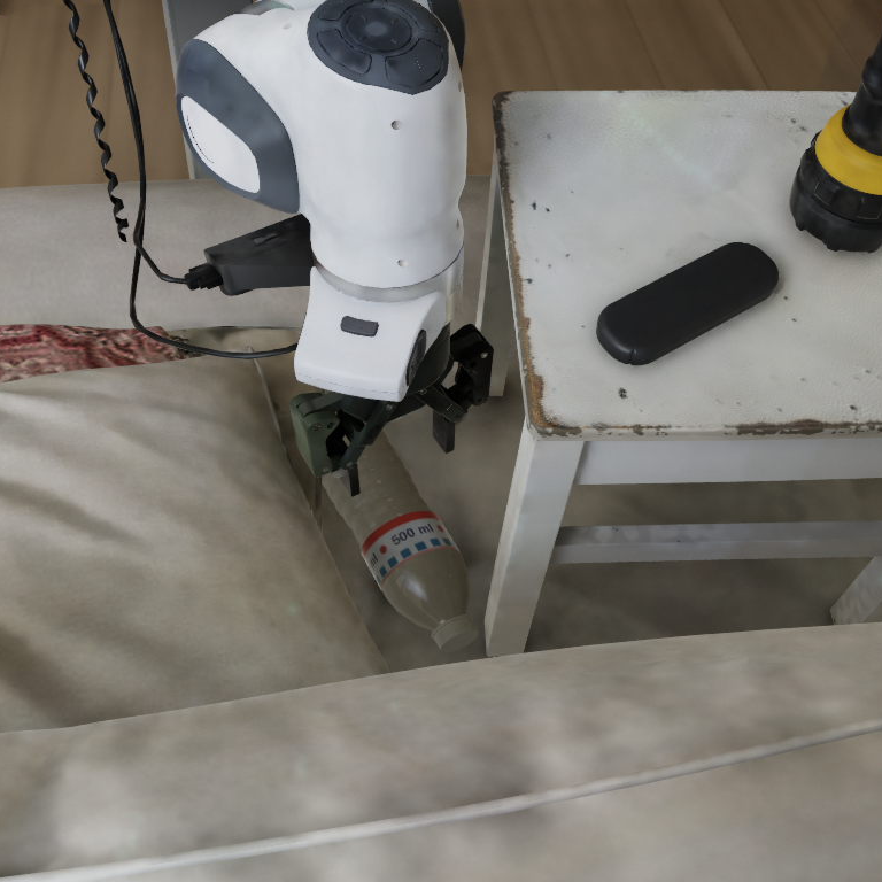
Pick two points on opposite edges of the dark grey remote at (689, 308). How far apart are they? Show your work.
True size ~ 3.9 cm
Edge pixels: (671, 272), (703, 334)
Size in pixels = sqrt((703 - 671)**2 + (334 - 272)**2) = 70 px
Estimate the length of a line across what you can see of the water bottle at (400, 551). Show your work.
True size ~ 6.1 cm
Edge pixels: (370, 570), (443, 526)
Size in pixels = sqrt((443 - 370)**2 + (570 - 526)**2) = 85 px
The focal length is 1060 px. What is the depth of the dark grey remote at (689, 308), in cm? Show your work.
Distance from the camera = focal length * true size / size in pixels = 1060 * 3.9 / 70 = 59.1 cm
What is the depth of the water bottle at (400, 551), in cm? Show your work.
Distance from the camera = focal length * true size / size in pixels = 1060 * 6.1 / 85 = 76.1 cm
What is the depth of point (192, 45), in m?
0.57
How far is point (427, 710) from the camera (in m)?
0.38
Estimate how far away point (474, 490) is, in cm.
84.7
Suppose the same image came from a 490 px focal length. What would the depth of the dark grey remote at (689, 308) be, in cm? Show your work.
Distance from the camera = focal length * true size / size in pixels = 490 * 3.9 / 70 = 27.3 cm
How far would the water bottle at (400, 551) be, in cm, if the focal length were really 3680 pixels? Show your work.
Distance from the camera = focal length * true size / size in pixels = 3680 * 6.1 / 85 = 264.1 cm
